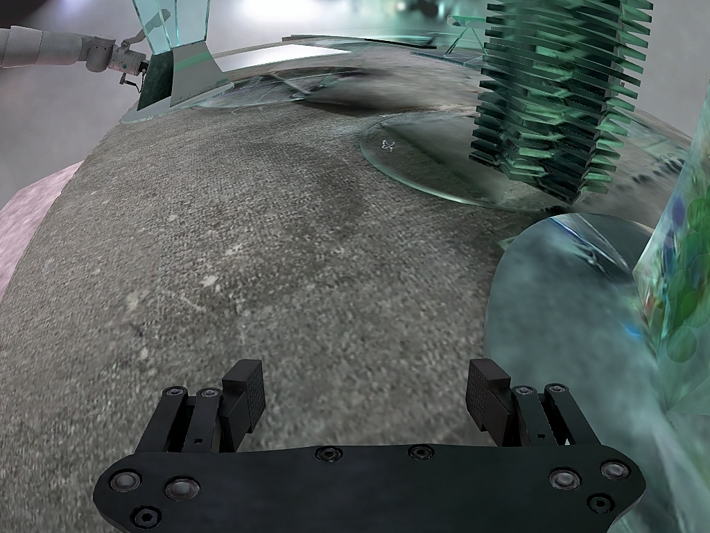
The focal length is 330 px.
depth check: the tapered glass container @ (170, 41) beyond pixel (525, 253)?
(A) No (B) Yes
B
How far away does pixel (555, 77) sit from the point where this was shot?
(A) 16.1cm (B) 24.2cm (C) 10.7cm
A
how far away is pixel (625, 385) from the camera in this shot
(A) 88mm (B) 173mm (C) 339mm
A
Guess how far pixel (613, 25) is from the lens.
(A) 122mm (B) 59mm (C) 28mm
A
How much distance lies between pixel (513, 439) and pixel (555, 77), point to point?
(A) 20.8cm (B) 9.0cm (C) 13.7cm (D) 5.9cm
A
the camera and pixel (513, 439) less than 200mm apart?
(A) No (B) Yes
B
